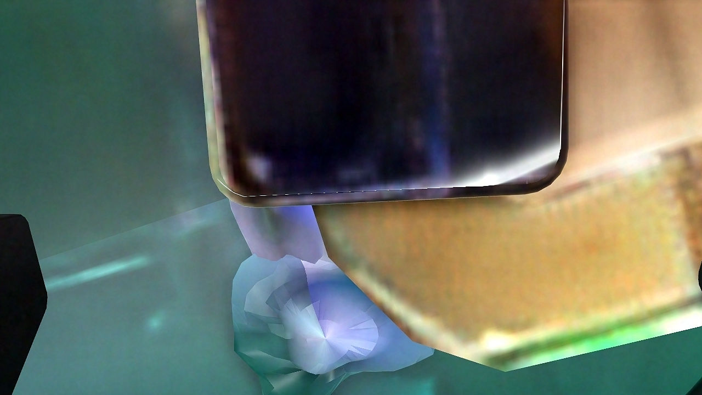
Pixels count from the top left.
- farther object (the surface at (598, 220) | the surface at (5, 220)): The surface at (598, 220)
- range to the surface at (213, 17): 111 mm
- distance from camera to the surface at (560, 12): 112 mm
